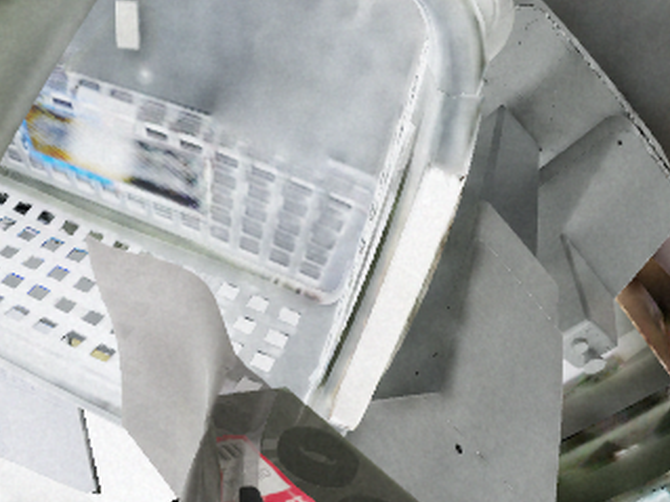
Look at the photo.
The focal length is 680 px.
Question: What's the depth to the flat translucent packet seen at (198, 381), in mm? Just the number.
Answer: 149

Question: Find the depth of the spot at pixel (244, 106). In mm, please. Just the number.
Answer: 302

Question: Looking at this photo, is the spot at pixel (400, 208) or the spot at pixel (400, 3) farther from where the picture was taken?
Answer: spot at pixel (400, 3)

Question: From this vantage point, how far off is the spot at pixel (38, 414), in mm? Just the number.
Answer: 442

